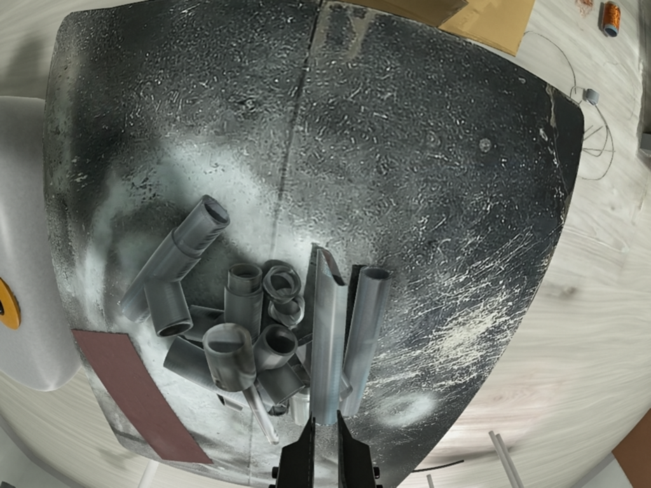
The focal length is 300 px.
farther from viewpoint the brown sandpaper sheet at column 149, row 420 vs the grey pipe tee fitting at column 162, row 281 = the brown sandpaper sheet
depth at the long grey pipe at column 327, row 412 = 7 inches
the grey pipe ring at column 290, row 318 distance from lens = 8 inches
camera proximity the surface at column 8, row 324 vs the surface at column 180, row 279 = the surface at column 180, row 279
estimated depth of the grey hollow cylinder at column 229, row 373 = 7 inches
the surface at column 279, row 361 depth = 8 inches
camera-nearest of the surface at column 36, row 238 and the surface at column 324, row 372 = the surface at column 324, row 372
